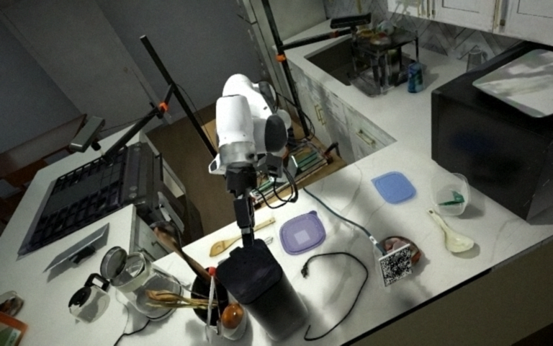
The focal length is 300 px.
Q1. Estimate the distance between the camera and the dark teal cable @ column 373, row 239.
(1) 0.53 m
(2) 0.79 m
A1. (2) 0.79 m

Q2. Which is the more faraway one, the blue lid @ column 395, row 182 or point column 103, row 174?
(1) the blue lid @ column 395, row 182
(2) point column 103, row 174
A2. (2) point column 103, row 174

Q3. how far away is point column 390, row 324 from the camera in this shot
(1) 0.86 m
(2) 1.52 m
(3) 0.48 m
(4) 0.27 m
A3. (1) 0.86 m

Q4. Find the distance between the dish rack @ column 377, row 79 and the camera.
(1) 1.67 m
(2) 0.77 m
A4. (1) 1.67 m

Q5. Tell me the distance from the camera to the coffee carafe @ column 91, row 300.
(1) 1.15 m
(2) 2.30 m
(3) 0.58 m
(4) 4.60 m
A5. (1) 1.15 m

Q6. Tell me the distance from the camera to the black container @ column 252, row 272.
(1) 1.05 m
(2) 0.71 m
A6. (2) 0.71 m

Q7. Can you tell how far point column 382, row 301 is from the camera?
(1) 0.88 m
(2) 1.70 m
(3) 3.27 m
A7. (1) 0.88 m

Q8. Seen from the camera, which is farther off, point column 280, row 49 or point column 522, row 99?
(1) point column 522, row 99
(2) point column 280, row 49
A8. (2) point column 280, row 49

